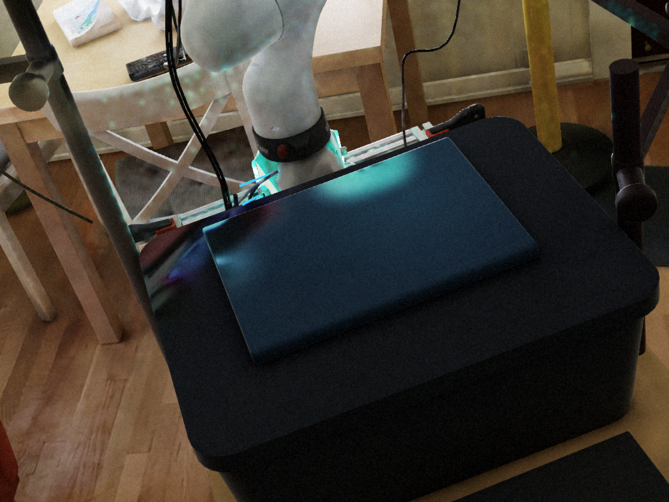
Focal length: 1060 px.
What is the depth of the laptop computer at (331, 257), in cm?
132.7
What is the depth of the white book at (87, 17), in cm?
256.0
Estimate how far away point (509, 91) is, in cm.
323.7
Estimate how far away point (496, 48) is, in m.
3.173
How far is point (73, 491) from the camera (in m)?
2.438
